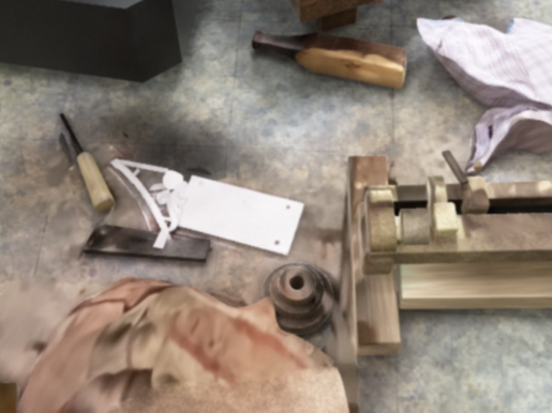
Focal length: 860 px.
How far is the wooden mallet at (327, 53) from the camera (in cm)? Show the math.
Real span ~ 30.8 cm
Edges: (253, 39), (406, 69)
Apparent span = sqrt((406 - 253)**2 + (69 - 39)**2) = 156 px
Distance = focal length * real span / apparent span = 860 * 30.8 / 156 = 169.8 cm
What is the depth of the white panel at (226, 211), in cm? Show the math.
Real span ~ 21.4 cm
Edges: (182, 199), (295, 230)
Apparent span = sqrt((295 - 182)**2 + (230 - 199)**2) = 117 px
Distance = focal length * real span / apparent span = 860 * 21.4 / 117 = 157.3 cm
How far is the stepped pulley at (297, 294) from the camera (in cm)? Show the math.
Real span ~ 12.4 cm
Edges: (278, 266), (319, 326)
Apparent span = sqrt((319 - 278)**2 + (326 - 266)**2) = 73 px
Distance = focal length * real span / apparent span = 860 * 12.4 / 73 = 146.1 cm
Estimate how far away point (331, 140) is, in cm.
162.0
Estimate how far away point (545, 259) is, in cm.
139.2
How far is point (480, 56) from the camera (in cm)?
160.1
